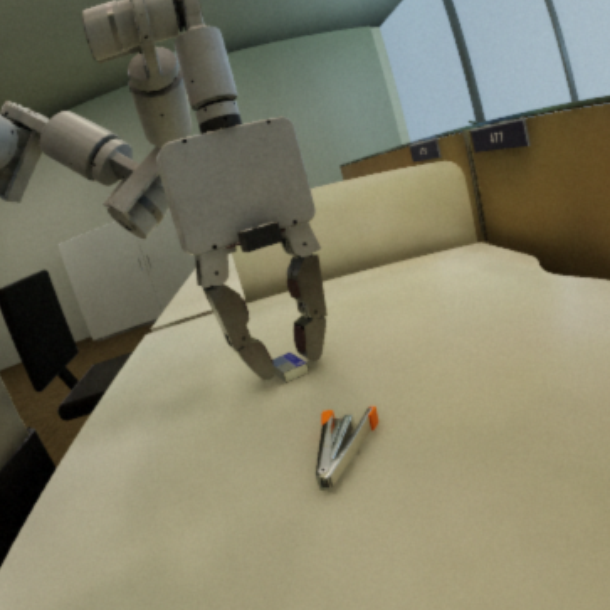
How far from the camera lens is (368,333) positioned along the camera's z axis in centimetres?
61.5

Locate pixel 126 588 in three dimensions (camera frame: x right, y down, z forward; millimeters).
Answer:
(-127, 194, 254)

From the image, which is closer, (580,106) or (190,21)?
(190,21)

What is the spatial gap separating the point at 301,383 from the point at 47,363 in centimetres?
146.3

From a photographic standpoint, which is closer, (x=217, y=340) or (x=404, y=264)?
(x=217, y=340)

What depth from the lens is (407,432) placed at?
0.364 m

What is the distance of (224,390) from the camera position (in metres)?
0.553

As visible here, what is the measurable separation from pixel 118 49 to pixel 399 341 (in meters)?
0.487

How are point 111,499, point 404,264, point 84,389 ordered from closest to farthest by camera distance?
point 111,499 < point 404,264 < point 84,389

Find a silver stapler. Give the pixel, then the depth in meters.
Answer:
(336,441), 0.356 meters

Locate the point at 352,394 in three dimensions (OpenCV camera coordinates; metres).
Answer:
(0.049, 0.092, 0.458)

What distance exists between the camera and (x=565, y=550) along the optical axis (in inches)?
7.86

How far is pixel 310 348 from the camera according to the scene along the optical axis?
542mm

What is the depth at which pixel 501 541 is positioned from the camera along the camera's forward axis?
0.732ft

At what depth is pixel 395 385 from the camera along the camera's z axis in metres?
0.451

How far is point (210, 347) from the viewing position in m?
0.747

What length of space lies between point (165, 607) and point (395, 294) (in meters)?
0.618

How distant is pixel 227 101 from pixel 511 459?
1.434 ft
